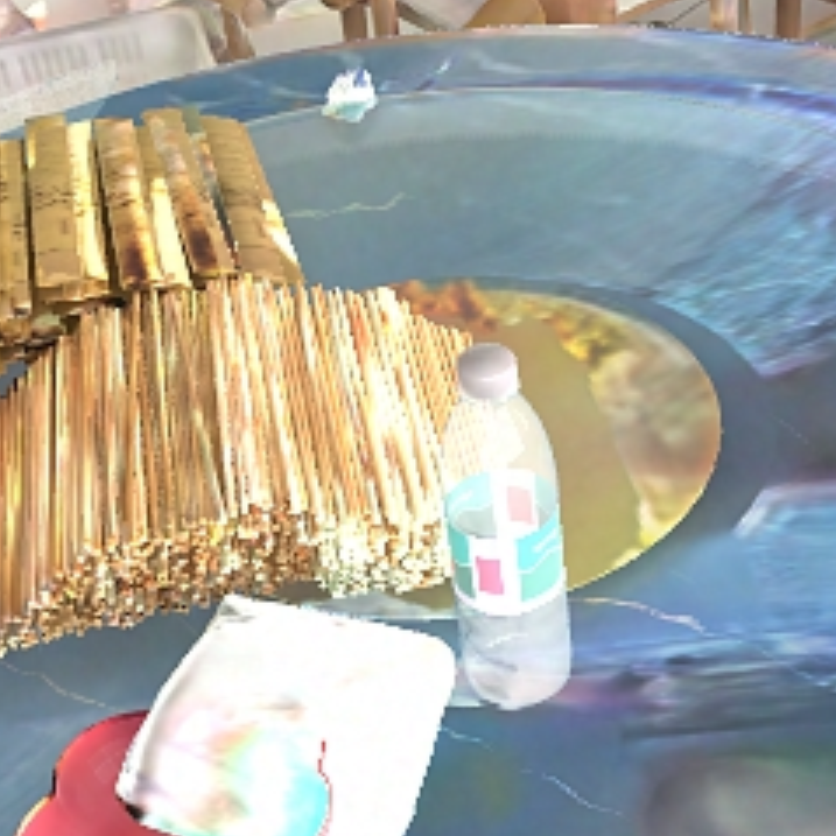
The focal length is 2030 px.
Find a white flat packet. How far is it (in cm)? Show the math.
Location: (257, 736)
Endpoints: (154, 701), (419, 790)
Size in the image = sqrt((419 - 154)**2 + (790 - 701)**2) = 280 px
True size ~ 15.7 cm
Depth = focal length * true size / size in the image = 2030 * 15.7 / 280 = 113.8 cm
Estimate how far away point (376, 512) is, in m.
1.283
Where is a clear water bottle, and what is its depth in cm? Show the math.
Location: (515, 606)
Endpoints: (447, 549), (559, 540)
Size in the image = sqrt((559 - 447)**2 + (549 - 540)**2) = 112 px
True size ~ 6.4 cm
Depth = focal length * true size / size in the image = 2030 * 6.4 / 112 = 116.0 cm
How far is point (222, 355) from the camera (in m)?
1.403
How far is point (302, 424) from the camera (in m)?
1.351
